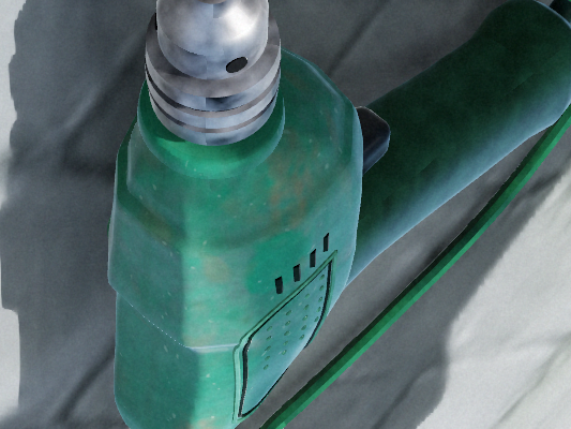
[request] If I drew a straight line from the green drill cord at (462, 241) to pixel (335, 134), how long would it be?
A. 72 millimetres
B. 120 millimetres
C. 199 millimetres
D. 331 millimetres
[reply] D
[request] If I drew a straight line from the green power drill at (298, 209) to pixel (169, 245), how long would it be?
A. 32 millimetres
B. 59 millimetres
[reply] A
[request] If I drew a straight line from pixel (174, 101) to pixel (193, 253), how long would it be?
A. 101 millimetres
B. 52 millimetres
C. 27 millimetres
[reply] B
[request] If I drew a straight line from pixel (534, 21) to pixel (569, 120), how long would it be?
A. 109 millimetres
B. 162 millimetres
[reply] B
